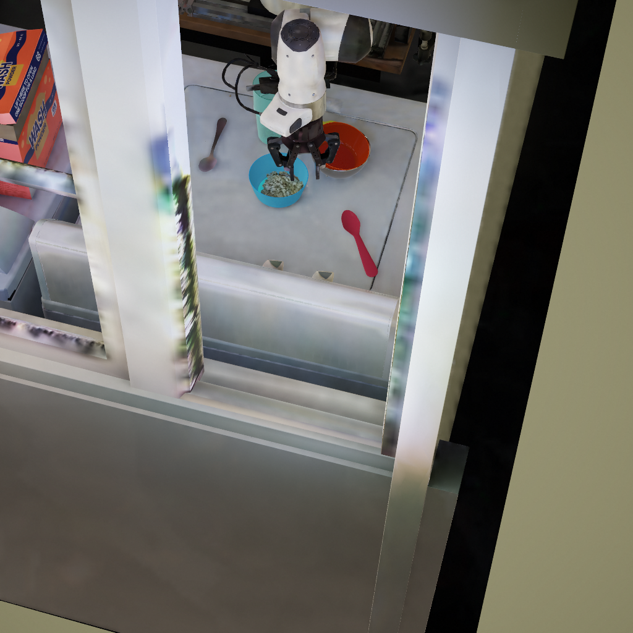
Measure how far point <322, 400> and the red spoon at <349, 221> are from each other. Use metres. 0.54 meters
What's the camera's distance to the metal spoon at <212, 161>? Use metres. 2.80 meters
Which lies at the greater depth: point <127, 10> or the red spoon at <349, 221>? the red spoon at <349, 221>
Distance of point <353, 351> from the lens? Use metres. 2.48 meters
